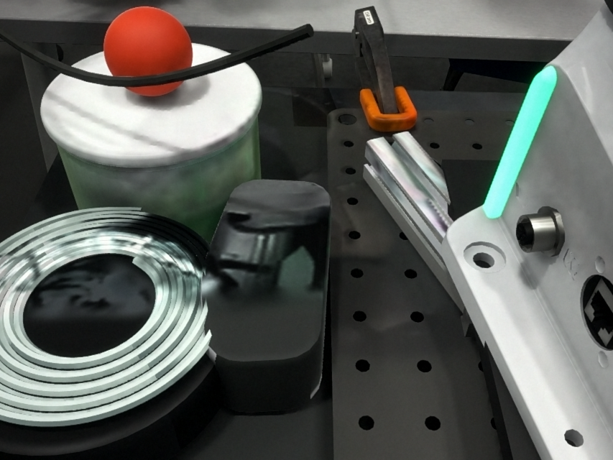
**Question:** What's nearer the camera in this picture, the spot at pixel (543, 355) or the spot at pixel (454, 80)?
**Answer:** The spot at pixel (543, 355)

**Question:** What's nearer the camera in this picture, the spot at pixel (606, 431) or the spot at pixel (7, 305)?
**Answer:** The spot at pixel (606, 431)

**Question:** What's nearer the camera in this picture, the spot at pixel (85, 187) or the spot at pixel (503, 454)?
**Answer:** The spot at pixel (503, 454)

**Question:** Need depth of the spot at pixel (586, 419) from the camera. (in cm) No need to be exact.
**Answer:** Approx. 19 centimetres

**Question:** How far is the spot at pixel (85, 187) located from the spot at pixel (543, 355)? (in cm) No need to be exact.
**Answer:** Approx. 21 centimetres

